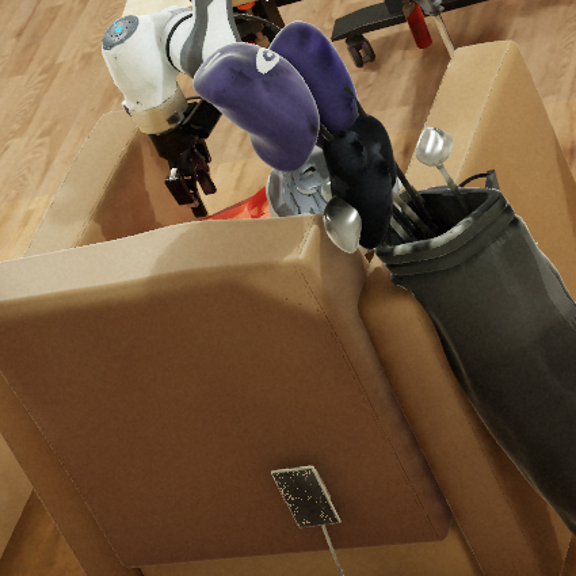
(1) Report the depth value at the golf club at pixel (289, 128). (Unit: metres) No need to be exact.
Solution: 3.8 m
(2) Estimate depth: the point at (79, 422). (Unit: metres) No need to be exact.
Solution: 4.2 m
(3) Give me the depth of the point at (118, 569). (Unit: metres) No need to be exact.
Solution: 4.5 m
